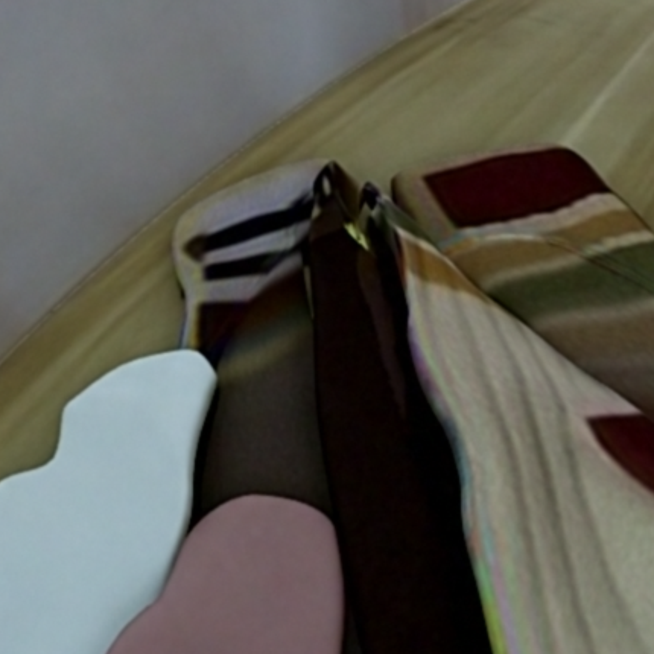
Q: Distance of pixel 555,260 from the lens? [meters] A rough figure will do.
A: 0.21 meters.
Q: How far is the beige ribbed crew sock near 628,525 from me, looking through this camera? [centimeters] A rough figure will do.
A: 13 centimeters.
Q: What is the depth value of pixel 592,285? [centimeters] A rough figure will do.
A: 19 centimeters.
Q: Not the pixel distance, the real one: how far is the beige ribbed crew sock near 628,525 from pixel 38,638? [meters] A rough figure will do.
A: 0.15 meters.
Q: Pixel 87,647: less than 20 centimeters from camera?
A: Yes.
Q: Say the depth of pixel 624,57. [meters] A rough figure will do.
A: 0.32 meters.
